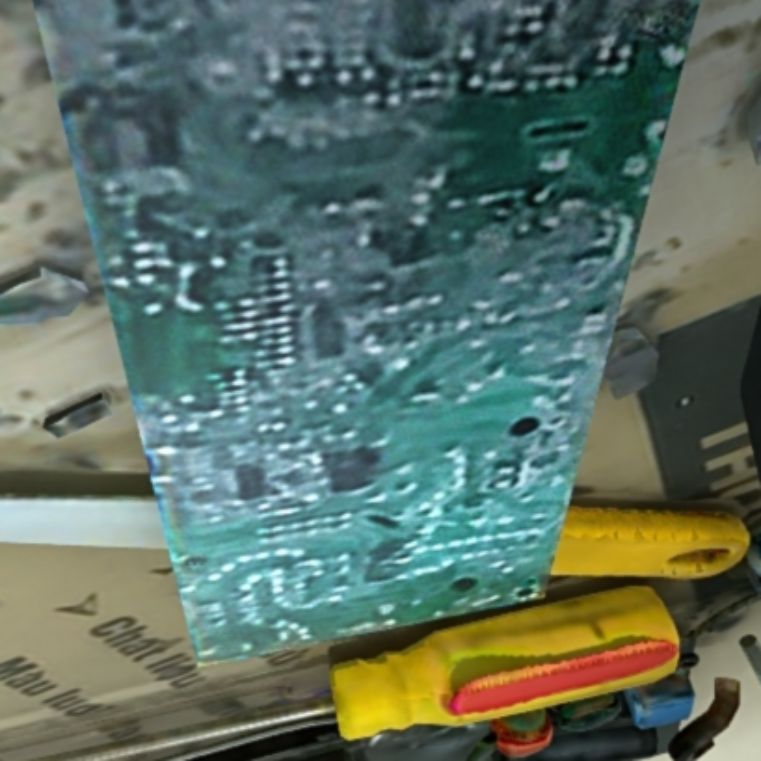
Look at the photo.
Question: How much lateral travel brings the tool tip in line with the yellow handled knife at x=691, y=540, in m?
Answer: I'd say 0.086 m right.

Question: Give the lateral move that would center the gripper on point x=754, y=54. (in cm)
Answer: About 6.2 cm right, I think.

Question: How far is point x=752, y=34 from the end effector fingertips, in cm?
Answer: 8.6 cm.

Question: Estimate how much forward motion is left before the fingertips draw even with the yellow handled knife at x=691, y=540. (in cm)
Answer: Close to 7.4 cm.

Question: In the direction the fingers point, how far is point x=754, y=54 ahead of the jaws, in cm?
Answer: 6.0 cm forward.

